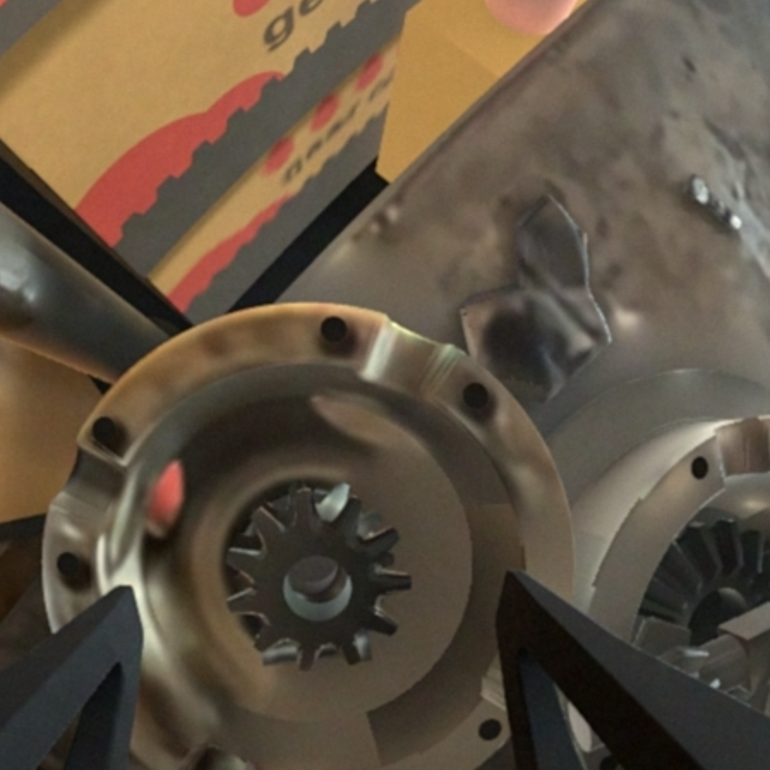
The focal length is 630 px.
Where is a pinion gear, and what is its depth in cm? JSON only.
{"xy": [302, 542], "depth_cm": 19.3}
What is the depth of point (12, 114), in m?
0.291
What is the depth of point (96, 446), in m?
0.185
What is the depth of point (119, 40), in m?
0.310
